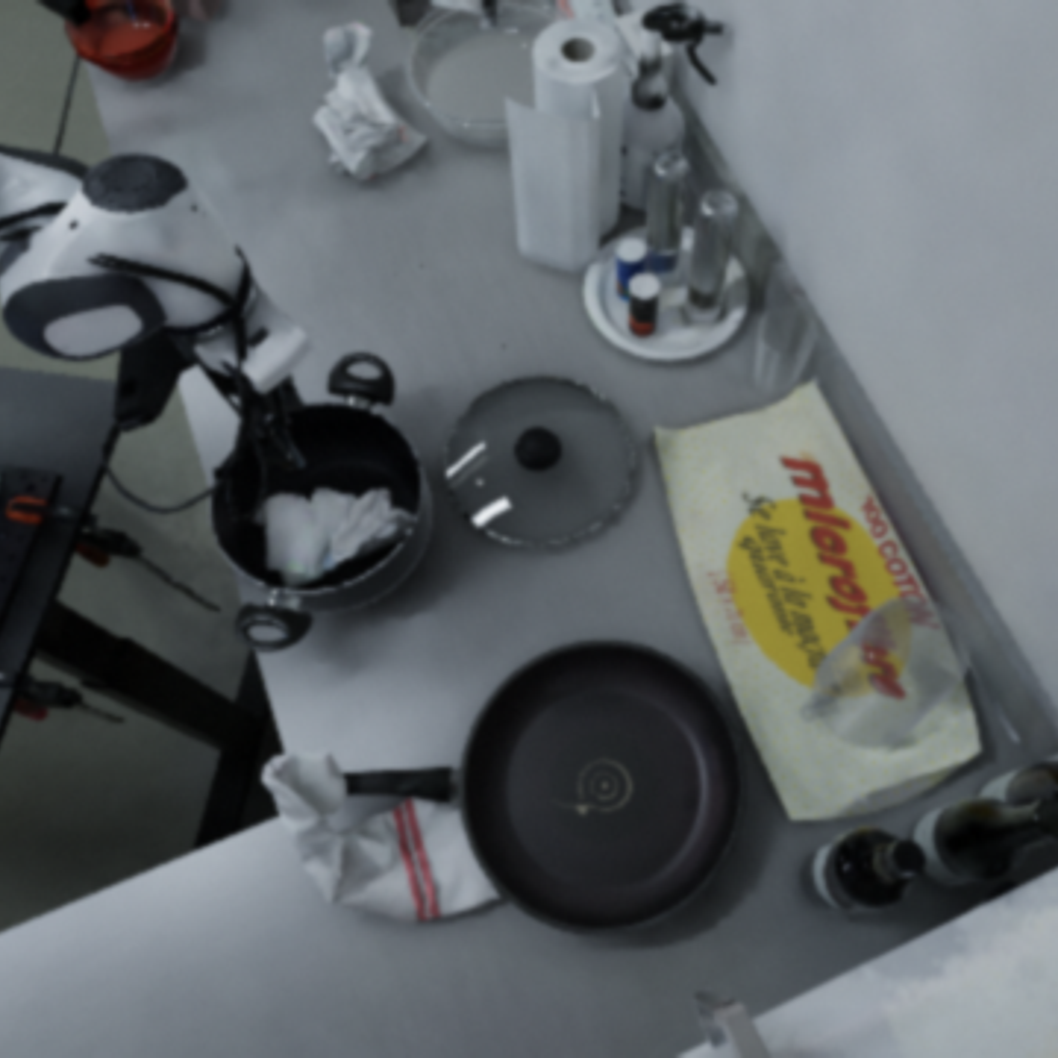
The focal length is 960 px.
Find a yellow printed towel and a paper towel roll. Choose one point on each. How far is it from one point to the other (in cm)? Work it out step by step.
Yellow printed towel: at (750, 501), depth ≈ 123.6 cm
Paper towel roll: at (574, 177), depth ≈ 121.1 cm
Difference in the image plane ≈ 46.5 cm
Depth difference = 123.6 − 121.1 = 2.5 cm
Straight-line distance = √(difference in the image plane² + depth difference²) = √(46.5² + 2.5²) = 46.6 cm
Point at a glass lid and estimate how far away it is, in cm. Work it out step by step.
Location: (512, 445)
Edges: (443, 461), (634, 461)
Span in pixels = 634 − 443 = 191 px
Physical span ≈ 24.7 cm
Distance from the camera = focal length × physical span / span in pixels = 960 × 24.7 / 191 = 124.1 cm
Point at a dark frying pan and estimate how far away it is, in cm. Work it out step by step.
Location: (630, 824)
Edges: (497, 687), (645, 928)
Span in pixels = √((645 − 497)² + (928 − 687)²) = 283 px
Physical span ≈ 30.0 cm
Distance from the camera = focal length × physical span / span in pixels = 960 × 30.0 / 283 = 101.8 cm
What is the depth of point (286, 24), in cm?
156.4
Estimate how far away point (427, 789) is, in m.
1.033
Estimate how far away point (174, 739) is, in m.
2.024
